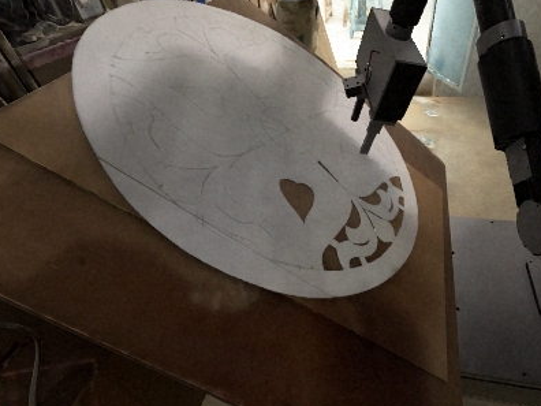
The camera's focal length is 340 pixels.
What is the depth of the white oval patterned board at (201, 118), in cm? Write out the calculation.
True size ≈ 56.7 cm
Opposite edges: (85, 31), (400, 267)
Apparent size = √((400 − 85)² + (267 − 31)²) = 394 px
Depth = focal length × true size / apparent size = 340 × 56.7 / 394 = 48.9 cm
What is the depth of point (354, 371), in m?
0.428
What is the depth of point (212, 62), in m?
0.573
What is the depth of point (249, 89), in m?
0.591
